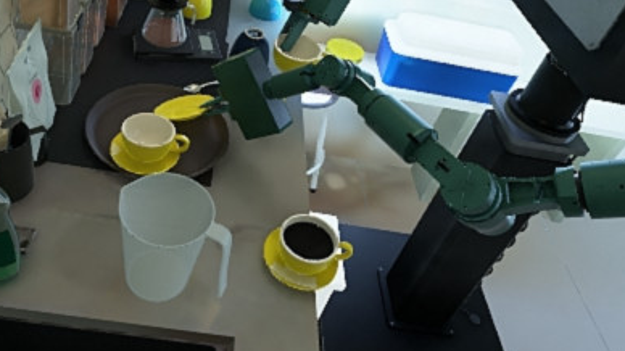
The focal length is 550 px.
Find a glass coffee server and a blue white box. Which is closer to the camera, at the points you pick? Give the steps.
Glass coffee server: at (160, 23), depth ≈ 123.0 cm
Blue white box: at (442, 71), depth ≈ 187.2 cm
Comparison: 123.0 < 187.2
Closer: glass coffee server
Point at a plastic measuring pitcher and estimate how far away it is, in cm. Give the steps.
Location: (169, 234)
Opposite edges: (171, 174), (180, 291)
Apparent size = sqrt((180 - 171)^2 + (291 - 174)^2) = 117 px
True size ≈ 17.2 cm
Depth = focal length * true size / apparent size = 550 * 17.2 / 117 = 80.9 cm
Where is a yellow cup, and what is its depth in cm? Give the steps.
Location: (318, 248)
Opposite edges: (285, 221), (328, 264)
Apparent size = sqrt((328 - 285)^2 + (264 - 221)^2) = 61 px
True size ≈ 9.6 cm
Depth = focal length * true size / apparent size = 550 * 9.6 / 61 = 86.6 cm
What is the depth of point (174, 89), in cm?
116.8
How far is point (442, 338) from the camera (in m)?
1.374
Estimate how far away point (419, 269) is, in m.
1.283
